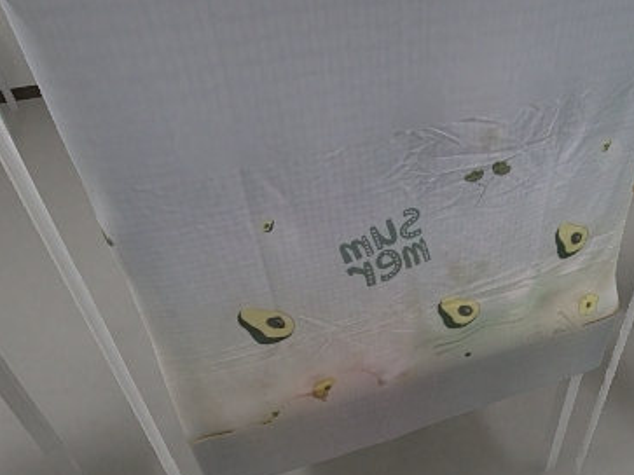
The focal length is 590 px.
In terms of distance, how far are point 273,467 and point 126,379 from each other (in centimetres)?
44.3

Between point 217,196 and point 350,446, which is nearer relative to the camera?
point 217,196

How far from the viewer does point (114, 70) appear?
0.744 metres

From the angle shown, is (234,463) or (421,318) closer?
(421,318)

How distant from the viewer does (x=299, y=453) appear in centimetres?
126.2

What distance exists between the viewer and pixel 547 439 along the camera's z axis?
166.3 centimetres

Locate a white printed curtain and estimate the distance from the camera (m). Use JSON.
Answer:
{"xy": [392, 254], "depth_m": 0.988}

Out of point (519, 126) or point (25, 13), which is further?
point (519, 126)

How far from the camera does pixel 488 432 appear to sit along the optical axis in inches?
74.36

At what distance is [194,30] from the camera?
73.4cm

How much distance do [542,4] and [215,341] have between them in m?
0.724

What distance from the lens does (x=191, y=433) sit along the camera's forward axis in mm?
1151

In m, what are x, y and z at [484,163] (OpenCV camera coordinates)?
(0.268, -0.118, 0.915)

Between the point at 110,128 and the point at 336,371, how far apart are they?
58.8 cm

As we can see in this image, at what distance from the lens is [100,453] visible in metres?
2.046

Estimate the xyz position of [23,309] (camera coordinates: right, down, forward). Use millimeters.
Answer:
(-1169, 311, 2671)

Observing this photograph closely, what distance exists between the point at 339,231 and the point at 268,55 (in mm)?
285

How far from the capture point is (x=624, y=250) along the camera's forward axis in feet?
8.380
